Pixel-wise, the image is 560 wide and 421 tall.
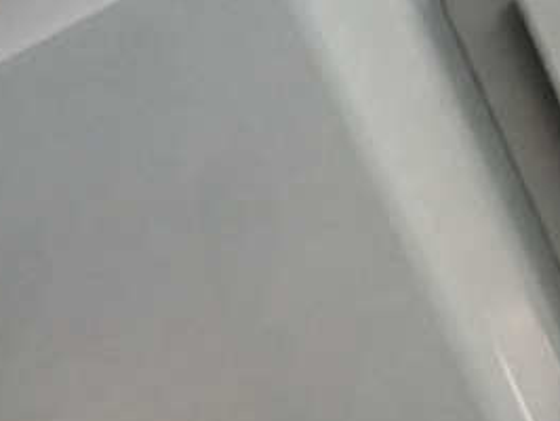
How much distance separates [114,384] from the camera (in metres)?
0.206

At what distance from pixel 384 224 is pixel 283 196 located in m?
0.015

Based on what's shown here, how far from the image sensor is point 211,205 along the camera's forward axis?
0.193m

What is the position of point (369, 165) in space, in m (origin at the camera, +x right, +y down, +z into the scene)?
(0.012, -0.006, 0.184)

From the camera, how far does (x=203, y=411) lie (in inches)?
7.97

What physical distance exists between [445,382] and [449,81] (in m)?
0.043

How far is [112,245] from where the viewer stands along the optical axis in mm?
200

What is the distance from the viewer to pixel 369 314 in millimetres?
189

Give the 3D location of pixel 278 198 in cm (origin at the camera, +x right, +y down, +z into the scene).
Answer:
(0.0, -0.2, 18.9)

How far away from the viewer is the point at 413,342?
0.617ft

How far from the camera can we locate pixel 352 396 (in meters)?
0.193

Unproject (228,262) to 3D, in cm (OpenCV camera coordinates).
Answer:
(-0.7, 0.7, 19.5)

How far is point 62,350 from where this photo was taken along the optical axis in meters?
0.208

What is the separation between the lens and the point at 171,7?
188 mm
